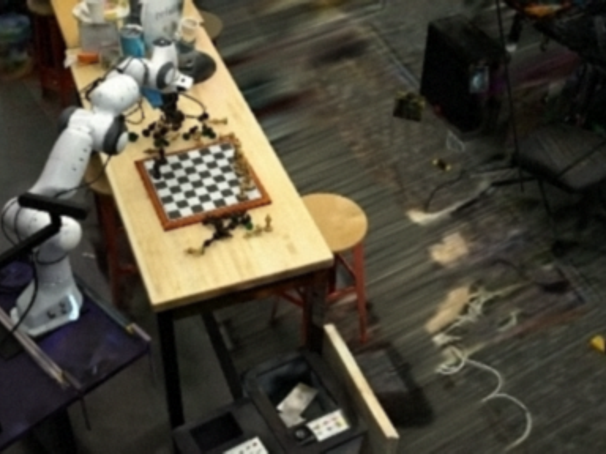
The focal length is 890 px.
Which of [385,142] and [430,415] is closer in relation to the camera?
[430,415]

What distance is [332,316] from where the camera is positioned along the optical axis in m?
3.917

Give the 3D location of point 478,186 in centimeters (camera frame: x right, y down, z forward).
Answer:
(90.3, -20.7, 458.2)

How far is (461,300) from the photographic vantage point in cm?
400.3

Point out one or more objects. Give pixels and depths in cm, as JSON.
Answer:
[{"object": "grey box", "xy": [90, 35], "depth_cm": 357.1}, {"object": "stool", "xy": [33, 5], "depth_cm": 458.0}, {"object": "chessboard", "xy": [174, 199], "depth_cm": 298.9}, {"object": "blue cylinder", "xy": [130, 46], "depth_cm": 347.5}]

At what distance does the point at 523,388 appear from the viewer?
3.653m

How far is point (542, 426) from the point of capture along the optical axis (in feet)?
11.552

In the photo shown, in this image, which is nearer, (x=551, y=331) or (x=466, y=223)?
(x=551, y=331)

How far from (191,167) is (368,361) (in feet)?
3.926

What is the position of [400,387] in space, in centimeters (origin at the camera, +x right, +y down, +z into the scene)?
(39.7, 65.6, 364.4)

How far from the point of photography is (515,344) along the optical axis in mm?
3823

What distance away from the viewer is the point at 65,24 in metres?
3.836

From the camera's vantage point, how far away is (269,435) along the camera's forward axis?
288.0 cm

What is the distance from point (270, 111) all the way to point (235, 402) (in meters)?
2.408

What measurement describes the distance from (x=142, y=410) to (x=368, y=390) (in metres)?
1.076

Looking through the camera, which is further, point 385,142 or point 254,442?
point 385,142

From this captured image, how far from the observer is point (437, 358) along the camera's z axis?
12.325 feet

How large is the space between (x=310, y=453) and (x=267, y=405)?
22.8 cm
